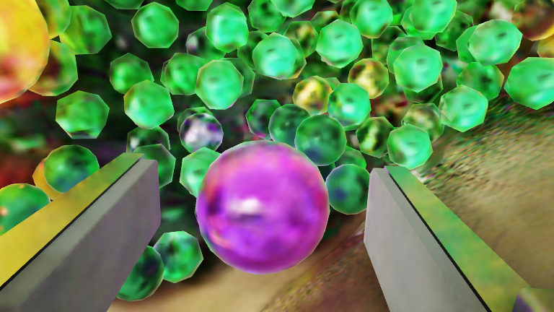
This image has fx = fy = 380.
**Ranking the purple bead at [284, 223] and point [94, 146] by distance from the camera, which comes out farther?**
Point [94, 146]

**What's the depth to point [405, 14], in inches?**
5.1 inches

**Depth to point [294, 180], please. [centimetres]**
7.5 centimetres

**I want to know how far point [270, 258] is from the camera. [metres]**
0.075 metres

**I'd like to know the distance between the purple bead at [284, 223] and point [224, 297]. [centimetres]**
5.4 centimetres

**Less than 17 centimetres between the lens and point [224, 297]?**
Yes

